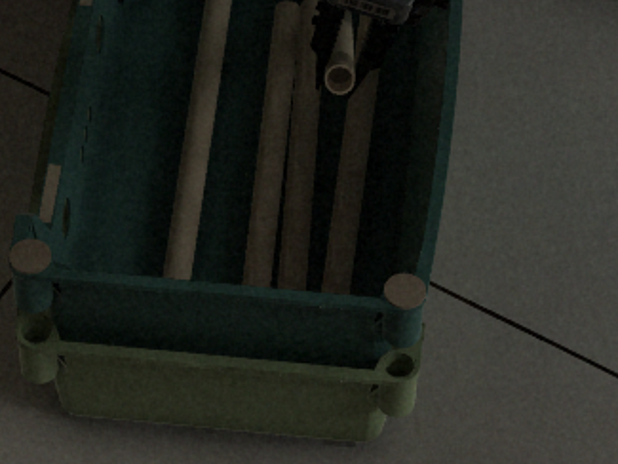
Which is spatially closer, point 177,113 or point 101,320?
point 101,320

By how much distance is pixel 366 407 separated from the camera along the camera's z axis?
172.0 cm

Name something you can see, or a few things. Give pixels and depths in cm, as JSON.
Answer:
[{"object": "light green tray", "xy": [213, 379], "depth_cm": 170.8}, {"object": "beige pole", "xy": [267, 187], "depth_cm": 176.8}]

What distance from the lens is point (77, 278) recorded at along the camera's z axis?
5.347 feet

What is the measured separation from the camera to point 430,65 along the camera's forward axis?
1.781 metres

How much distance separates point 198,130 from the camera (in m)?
1.792

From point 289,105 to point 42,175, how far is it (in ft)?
0.512

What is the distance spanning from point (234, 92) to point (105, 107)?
0.077m

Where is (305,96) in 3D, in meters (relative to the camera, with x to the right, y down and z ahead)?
(-0.002, -0.079, 1.809)

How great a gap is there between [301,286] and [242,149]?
0.381ft

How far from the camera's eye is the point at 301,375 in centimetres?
167.9

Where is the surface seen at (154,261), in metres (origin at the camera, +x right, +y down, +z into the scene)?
(-0.087, 0.017, 1.758)

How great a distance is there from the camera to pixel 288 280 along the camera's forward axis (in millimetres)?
1729

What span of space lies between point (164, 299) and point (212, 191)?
15.0cm

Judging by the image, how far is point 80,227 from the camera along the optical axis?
1.768 metres

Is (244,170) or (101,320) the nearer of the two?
(101,320)

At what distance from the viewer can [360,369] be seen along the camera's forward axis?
1.679m
